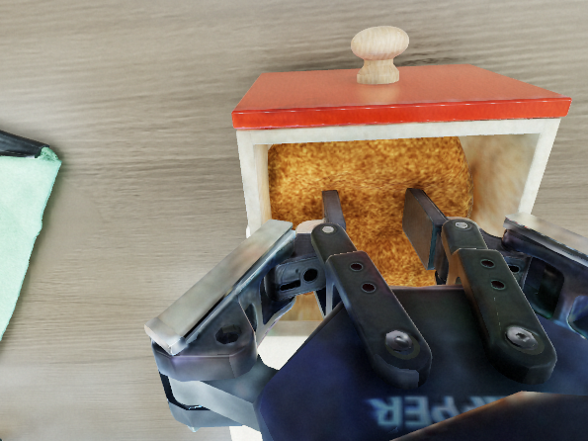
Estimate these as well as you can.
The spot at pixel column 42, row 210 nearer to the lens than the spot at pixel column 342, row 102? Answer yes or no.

No.

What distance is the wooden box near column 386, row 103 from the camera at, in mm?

About 119 millimetres from the camera.

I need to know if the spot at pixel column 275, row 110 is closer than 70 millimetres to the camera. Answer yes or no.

No.

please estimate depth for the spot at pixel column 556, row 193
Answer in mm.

It's roughly 235 millimetres from the lens.

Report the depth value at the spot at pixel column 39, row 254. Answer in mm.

It's 278 millimetres away.

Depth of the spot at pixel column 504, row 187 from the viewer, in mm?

The camera is 146 millimetres from the spot at pixel column 504, row 187.

